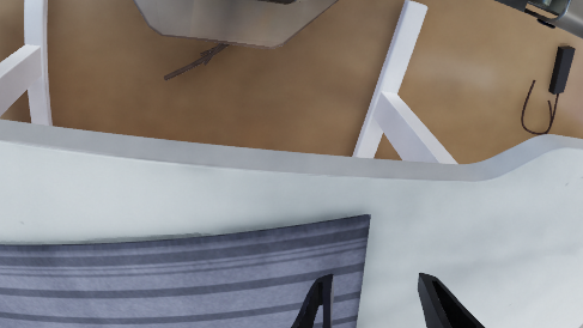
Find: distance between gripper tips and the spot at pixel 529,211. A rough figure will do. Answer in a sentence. The spot at pixel 529,211 lies roughly 4 inches from the fingertips.
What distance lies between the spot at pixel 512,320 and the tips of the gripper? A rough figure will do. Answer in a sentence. Measured from the fingertips, the spot at pixel 512,320 is 10 inches away.
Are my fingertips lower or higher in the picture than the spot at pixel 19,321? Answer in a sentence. The fingertips are higher in the picture.
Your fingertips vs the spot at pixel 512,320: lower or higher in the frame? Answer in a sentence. In the frame, the fingertips appear higher than the spot at pixel 512,320.
